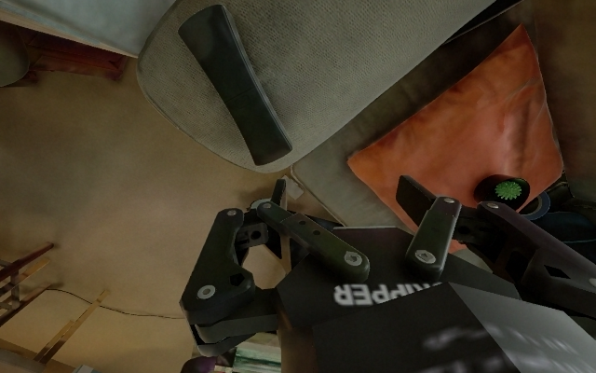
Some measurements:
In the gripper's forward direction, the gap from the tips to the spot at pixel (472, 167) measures 251 millimetres.
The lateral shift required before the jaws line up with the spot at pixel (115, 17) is 247 millimetres left.
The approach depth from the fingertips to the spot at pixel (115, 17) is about 144 millimetres.
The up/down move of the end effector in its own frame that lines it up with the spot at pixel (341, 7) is 147 millimetres up.
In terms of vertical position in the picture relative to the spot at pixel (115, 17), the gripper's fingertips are further down.
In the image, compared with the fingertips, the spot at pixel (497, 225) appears lower.
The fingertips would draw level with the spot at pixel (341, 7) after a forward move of 133 millimetres.
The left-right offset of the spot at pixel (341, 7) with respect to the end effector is 12 millimetres right.
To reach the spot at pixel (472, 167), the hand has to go right.
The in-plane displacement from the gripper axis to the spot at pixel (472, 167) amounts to 328 millimetres right and 83 millimetres down.
